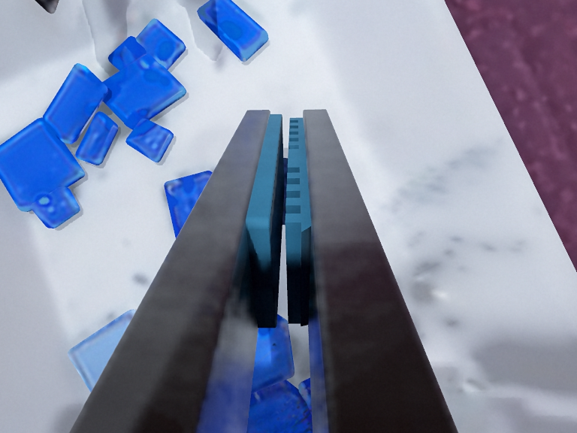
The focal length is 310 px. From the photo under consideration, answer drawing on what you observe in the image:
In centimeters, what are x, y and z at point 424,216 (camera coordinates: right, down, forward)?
(3.7, 0.0, 8.4)

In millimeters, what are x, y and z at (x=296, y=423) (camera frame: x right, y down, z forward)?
(2, 55, 82)

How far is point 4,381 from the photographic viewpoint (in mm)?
80

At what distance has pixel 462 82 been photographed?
74 millimetres

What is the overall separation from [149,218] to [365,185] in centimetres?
6.4

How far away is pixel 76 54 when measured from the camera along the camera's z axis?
9.4 centimetres

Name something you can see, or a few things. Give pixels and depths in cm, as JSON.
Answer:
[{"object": "blue tile", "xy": [240, 27], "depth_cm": 9.1}]

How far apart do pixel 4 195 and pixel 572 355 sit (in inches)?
6.10

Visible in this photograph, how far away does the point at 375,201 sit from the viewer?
0.090 metres

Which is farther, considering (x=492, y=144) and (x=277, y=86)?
(x=277, y=86)

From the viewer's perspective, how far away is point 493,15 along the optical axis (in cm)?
9.7

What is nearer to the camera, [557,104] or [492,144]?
[492,144]

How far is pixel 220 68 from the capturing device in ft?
0.308

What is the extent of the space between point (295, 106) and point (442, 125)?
0.041 m

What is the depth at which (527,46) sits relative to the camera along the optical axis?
3.78 inches

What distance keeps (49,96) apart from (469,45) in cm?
13.0

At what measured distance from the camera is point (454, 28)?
0.246 ft
